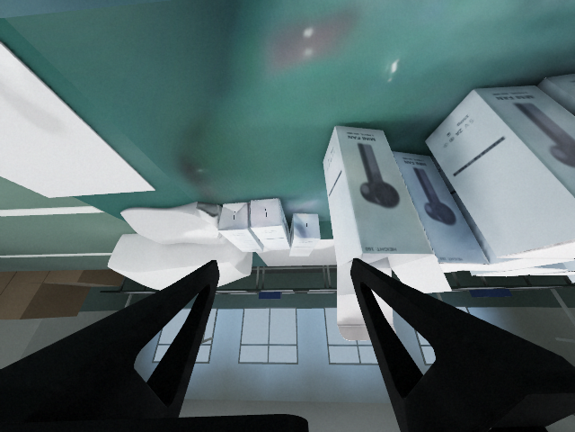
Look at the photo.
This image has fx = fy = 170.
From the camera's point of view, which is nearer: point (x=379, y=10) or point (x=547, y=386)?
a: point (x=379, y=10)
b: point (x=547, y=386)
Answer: b
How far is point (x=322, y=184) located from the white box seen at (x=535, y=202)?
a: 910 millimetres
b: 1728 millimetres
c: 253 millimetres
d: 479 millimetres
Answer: c
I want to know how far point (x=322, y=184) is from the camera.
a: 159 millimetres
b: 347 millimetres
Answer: b
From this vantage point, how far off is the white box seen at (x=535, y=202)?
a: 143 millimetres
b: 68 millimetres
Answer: a
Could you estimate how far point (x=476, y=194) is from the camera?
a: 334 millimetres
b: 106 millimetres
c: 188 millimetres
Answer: c
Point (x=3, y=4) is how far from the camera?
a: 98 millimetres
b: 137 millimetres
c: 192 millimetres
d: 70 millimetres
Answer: b
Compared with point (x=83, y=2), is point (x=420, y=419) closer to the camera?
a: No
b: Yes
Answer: b
